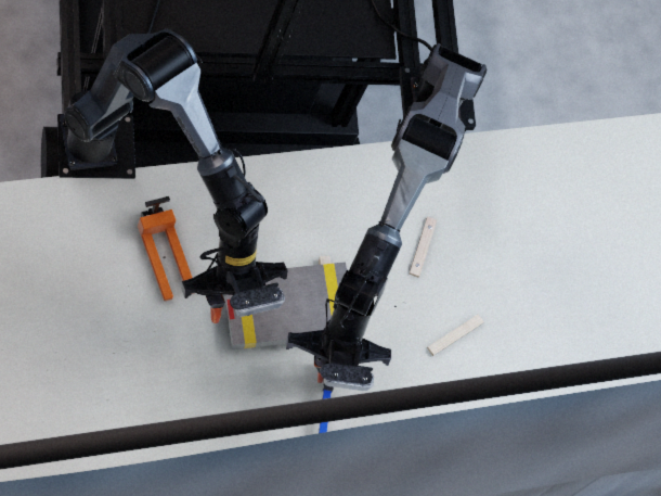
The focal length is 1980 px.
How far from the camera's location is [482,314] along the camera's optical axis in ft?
10.780

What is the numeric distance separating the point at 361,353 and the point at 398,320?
171 mm

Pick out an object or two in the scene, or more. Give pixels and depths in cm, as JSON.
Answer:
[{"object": "pallet jack", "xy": [148, 225], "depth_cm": 317.7}]

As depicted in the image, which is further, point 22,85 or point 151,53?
point 22,85

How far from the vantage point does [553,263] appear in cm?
334.9

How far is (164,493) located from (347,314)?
1.040 meters

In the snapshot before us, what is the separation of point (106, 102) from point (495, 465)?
1091 mm

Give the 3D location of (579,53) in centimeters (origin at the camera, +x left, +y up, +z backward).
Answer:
(-55.4, 43.2, -441.1)

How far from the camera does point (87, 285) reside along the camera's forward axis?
10.357 feet

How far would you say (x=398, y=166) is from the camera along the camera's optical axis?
299.8 centimetres

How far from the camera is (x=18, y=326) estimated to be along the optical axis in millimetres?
3108

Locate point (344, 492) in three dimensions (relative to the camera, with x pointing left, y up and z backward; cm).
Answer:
(-1.5, -26.1, -212.7)

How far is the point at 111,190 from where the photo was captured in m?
3.227

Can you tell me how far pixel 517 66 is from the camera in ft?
14.316

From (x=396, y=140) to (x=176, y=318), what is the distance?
1.554 feet

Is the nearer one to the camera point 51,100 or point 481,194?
point 481,194

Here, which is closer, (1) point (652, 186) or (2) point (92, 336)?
(2) point (92, 336)

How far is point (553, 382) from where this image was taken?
1.917 meters
